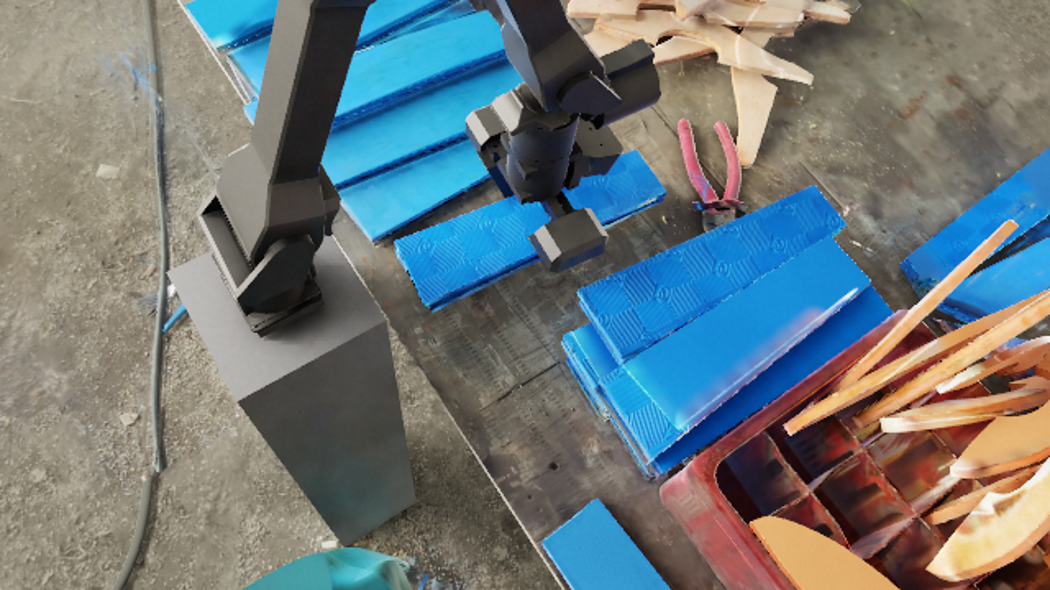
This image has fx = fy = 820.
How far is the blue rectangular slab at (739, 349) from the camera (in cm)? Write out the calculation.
Real size ≈ 7.3 cm
Edge pixels: (708, 311), (759, 374)
Size in the image = √((759 - 708)² + (374 - 311)²) = 81 px
Depth = focal length × real size / size in the image = 820 × 7.3 / 81 = 73.9 cm
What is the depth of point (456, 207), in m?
0.918
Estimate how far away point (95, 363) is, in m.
1.470
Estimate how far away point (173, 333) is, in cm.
150.8
